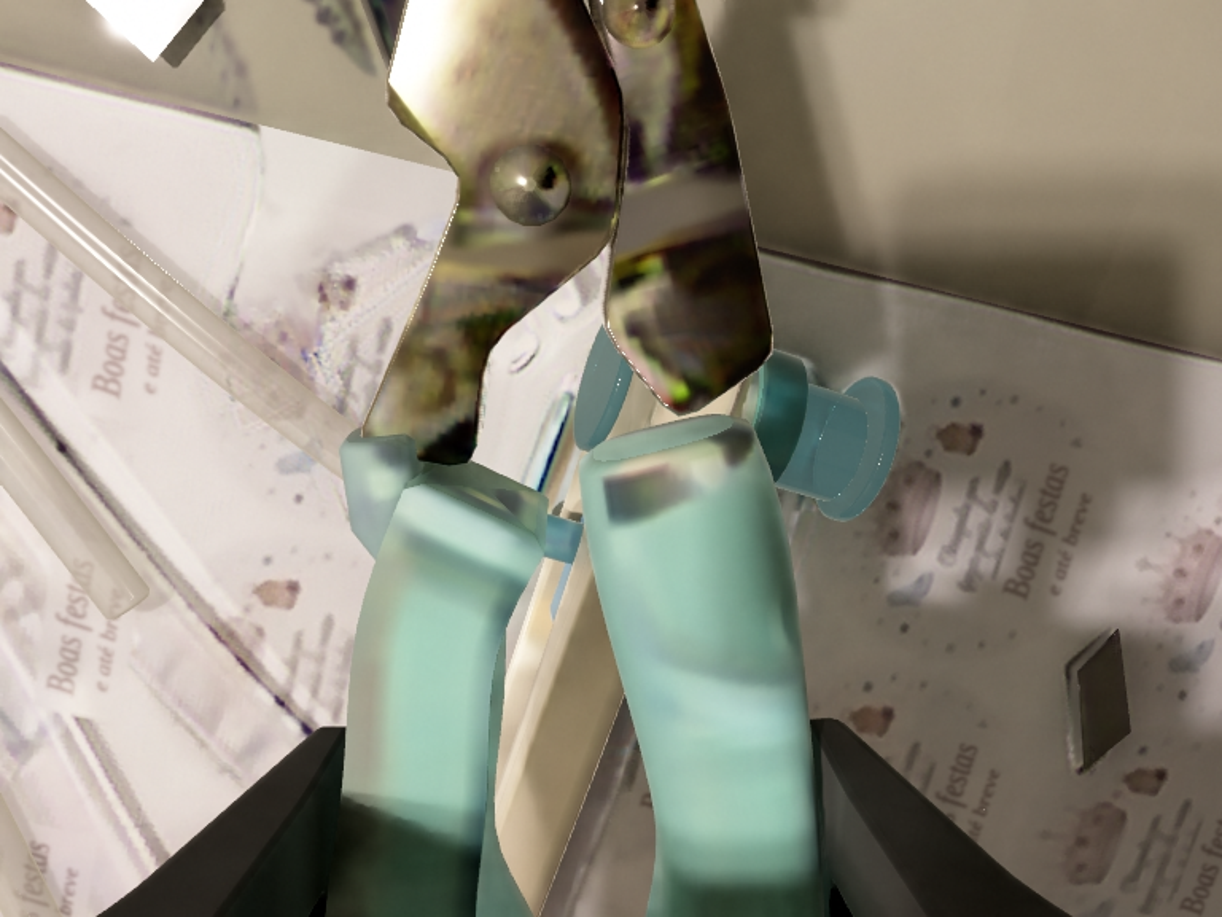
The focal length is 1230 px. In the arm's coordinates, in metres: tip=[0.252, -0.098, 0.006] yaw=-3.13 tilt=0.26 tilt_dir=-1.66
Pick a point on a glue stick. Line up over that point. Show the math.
Glue stick: at (124, 586)
Spot straight below the gripper: (573, 588)
Offset right in the image ≈ -0.066 m
Offset up in the image ≈ -0.003 m
Image right, in the arm's axes = (cos(yaw), sin(yaw)) = (cos(-3.13), sin(-3.13)) = (-1.000, -0.012)
Image up, in the arm's axes = (-sin(yaw), cos(yaw)) = (0.012, -1.000)
Move = offset right · image right + offset up · image up = -0.066 · (-1.000, -0.012) + (-0.003) · (0.012, -1.000) = (0.066, 0.004) m
Goal = tip + move = (0.252, -0.098) + (0.066, 0.004) = (0.318, -0.094) m
Length of the move = √(0.066² + 0.004²) = 0.066 m
Lined up before moving (within 0.02 m)? 0.066 ≥ 0.02, so no
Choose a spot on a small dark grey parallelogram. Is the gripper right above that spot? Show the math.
Small dark grey parallelogram: at (1108, 690)
Spot straight below the gripper: (573, 588)
Offset right in the image ≈ 0.085 m
Offset up in the image ≈ -0.028 m
Image right, in the arm's axes = (cos(yaw), sin(yaw)) = (cos(-3.13), sin(-3.13)) = (-1.000, -0.012)
Image up, in the arm's axes = (-sin(yaw), cos(yaw)) = (0.012, -1.000)
Move = offset right · image right + offset up · image up = 0.085 · (-1.000, -0.012) + (-0.028) · (0.012, -1.000) = (-0.085, 0.027) m
Goal = tip + move = (0.252, -0.098) + (-0.085, 0.027) = (0.167, -0.071) m
Length of the move = √((-0.085)² + 0.027²) = 0.089 m
Lined up (within 0.02 m)? 0.089 ≥ 0.02, so no
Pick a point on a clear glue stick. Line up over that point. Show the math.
Clear glue stick: at (180, 327)
Spot straight below the gripper: (573, 588)
Offset right in the image ≈ -0.054 m
Offset up in the image ≈ 0.035 m
Image right, in the arm's axes = (cos(yaw), sin(yaw)) = (cos(-3.13), sin(-3.13)) = (-1.000, -0.012)
Image up, in the arm's axes = (-sin(yaw), cos(yaw)) = (0.012, -1.000)
Move = offset right · image right + offset up · image up = -0.054 · (-1.000, -0.012) + 0.035 · (0.012, -1.000) = (0.054, -0.034) m
Goal = tip + move = (0.252, -0.098) + (0.054, -0.034) = (0.306, -0.132) m
Length of the move = √(0.054² + (-0.034)²) = 0.064 m
Lined up before moving (within 0.02 m)? 0.064 ≥ 0.02, so no
